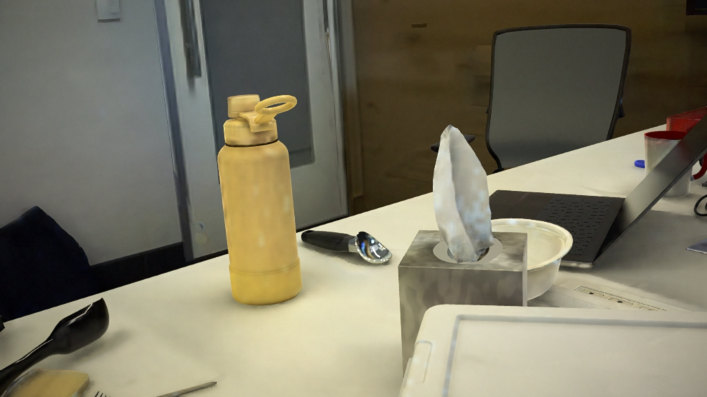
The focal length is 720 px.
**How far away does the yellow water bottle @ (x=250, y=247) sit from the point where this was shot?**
90.2 centimeters

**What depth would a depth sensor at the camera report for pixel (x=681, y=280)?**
92.6 centimeters

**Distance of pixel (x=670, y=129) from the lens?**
183.8 centimeters

